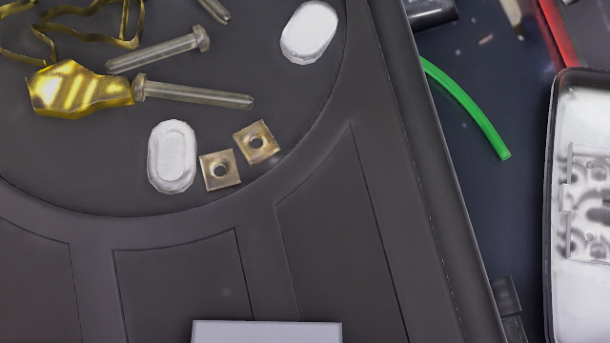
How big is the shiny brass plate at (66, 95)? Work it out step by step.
True span ~ 1.8 cm
Opposite edges: (31, 99), (120, 76)
Apparent span = sqrt((120 - 31)**2 + (99 - 76)**2) = 92 px
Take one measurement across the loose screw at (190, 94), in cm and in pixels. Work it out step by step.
True span ~ 2.4 cm
Opposite edges: (131, 86), (252, 103)
Apparent span = sqrt((252 - 131)**2 + (103 - 86)**2) = 122 px
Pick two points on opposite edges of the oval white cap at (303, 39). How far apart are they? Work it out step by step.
True span ~ 1.5 cm
Opposite edges: (290, 60), (327, 3)
Apparent span = sqrt((327 - 290)**2 + (60 - 3)**2) = 68 px
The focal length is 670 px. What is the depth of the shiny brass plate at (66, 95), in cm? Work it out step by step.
Depth = focal length * true span / apparent span = 670 * 1.8 / 92 = 13.1 cm
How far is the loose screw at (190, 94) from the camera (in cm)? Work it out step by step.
Depth = focal length * true span / apparent span = 670 * 2.4 / 122 = 13.2 cm
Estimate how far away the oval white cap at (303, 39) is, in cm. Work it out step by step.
Depth = focal length * true span / apparent span = 670 * 1.5 / 68 = 14.8 cm
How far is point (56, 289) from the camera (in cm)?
12.7
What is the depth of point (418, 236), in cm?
13.2
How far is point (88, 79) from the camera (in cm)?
13.6
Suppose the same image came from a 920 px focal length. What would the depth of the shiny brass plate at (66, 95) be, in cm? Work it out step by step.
Depth = focal length * true span / apparent span = 920 * 1.8 / 92 = 18.0 cm
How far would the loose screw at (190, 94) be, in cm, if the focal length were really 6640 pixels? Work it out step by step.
Depth = focal length * true span / apparent span = 6640 * 2.4 / 122 = 130.6 cm
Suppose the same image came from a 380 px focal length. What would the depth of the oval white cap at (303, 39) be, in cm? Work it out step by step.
Depth = focal length * true span / apparent span = 380 * 1.5 / 68 = 8.4 cm
